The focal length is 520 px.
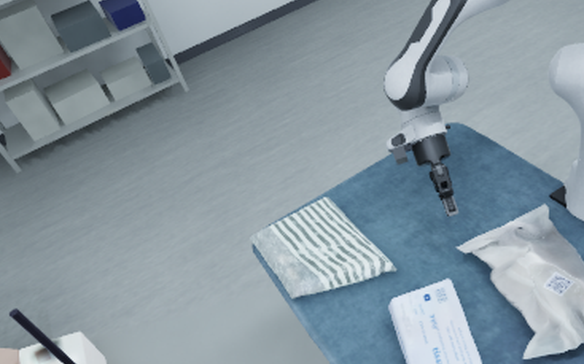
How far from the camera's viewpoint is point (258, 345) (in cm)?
199.8

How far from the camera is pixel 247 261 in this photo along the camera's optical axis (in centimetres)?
235.4

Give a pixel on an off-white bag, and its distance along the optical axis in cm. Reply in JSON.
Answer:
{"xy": [535, 251], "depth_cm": 102.4}

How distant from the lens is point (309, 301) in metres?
1.163

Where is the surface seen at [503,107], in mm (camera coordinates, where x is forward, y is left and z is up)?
(2698, -1121, 396)

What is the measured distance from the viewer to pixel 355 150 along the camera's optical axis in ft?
9.042

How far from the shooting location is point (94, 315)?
2.358 m

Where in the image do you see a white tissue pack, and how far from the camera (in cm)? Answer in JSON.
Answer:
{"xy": [428, 309], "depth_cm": 96.2}

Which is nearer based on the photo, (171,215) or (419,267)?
(419,267)

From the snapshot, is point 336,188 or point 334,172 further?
point 334,172

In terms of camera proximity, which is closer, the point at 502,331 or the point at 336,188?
the point at 502,331

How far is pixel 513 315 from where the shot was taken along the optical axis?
997 mm

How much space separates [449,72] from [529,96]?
1.987 meters

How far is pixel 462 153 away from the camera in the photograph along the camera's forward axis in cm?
139.7

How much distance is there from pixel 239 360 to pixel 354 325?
1.020 m

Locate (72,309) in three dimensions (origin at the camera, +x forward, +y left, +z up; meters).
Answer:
(2.426, 0.992, -0.580)

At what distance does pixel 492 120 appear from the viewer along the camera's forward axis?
104.07 inches

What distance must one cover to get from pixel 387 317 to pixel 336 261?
0.181 metres

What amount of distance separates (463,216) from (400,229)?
0.155m
